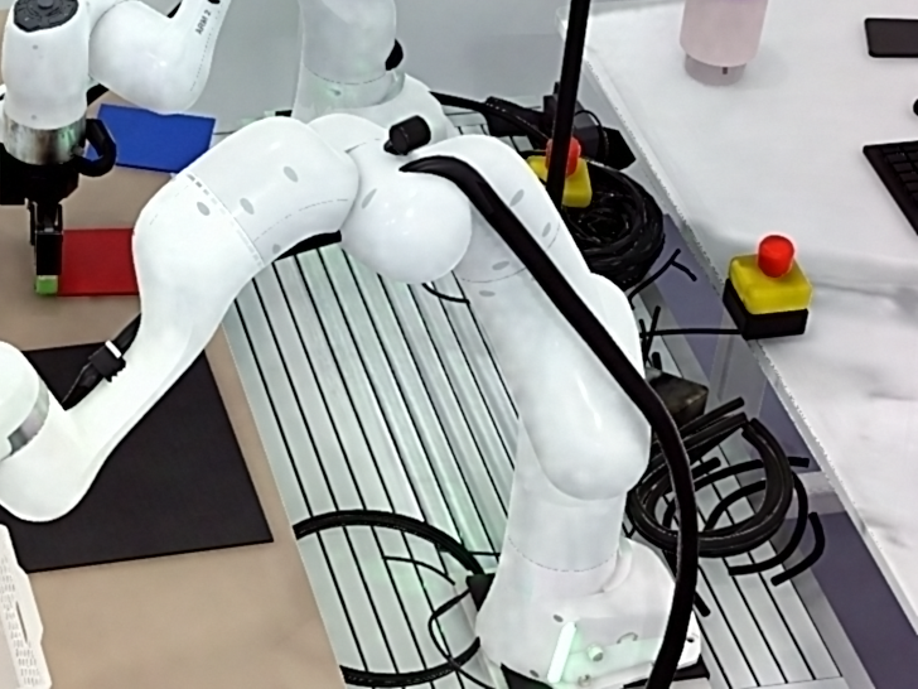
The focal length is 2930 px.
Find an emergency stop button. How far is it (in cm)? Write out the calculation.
Pixel: (773, 285)
Opposite edges: (749, 253), (785, 336)
Span in the image = √((785 − 749)² + (336 − 253)²) = 90 px
Real span ≈ 10.0 cm
Depth = focal length × real span ÷ span in the image = 2930 × 10.0 ÷ 90 = 325.6 cm
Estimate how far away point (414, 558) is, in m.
3.08
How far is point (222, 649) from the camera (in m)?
2.76
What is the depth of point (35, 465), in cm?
251.4
